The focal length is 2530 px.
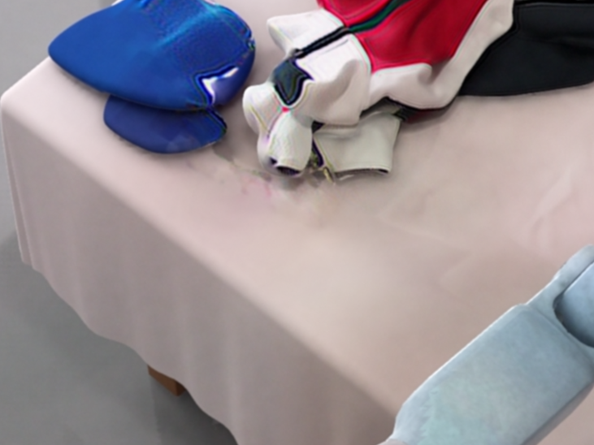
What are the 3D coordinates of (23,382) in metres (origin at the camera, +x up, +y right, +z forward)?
(-0.204, -0.347, 3.227)

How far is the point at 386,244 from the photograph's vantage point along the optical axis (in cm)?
270.6

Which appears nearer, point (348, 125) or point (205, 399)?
point (348, 125)

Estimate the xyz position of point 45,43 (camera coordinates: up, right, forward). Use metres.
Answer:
(0.252, -0.352, 3.557)

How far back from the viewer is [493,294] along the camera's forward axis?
8.749ft

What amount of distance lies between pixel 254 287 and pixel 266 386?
0.477 ft

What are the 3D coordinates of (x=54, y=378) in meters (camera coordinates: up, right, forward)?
(-0.199, -0.309, 3.228)

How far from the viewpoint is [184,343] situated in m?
2.891

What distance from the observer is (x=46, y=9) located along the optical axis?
3.594 m

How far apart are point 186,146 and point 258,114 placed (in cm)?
10.2

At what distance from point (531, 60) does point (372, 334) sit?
1.293ft

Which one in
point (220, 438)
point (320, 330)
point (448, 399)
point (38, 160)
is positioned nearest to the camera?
point (448, 399)

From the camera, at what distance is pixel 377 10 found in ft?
9.100

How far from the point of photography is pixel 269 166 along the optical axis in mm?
2720

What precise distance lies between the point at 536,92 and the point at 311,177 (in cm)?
27.5

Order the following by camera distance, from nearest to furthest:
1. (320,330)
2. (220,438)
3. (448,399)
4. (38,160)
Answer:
(448,399) < (320,330) < (38,160) < (220,438)

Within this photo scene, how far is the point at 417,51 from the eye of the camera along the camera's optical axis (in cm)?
274.6

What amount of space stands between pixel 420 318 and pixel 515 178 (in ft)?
0.692

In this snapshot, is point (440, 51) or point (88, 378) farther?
point (88, 378)

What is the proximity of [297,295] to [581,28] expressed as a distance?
18.18 inches

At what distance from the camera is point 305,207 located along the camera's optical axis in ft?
8.982

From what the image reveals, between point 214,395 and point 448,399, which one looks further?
point 214,395

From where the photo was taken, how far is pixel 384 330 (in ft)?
8.674
